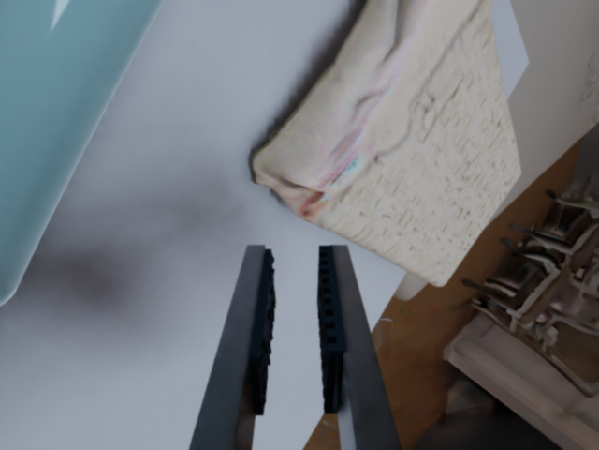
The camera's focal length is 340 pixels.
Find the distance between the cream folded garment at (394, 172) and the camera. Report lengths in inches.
approx. 7.3 in
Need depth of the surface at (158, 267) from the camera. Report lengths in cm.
approx. 15.9 cm
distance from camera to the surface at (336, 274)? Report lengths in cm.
approx. 9.6 cm
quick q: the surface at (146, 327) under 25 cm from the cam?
yep
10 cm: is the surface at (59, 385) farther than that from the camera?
yep
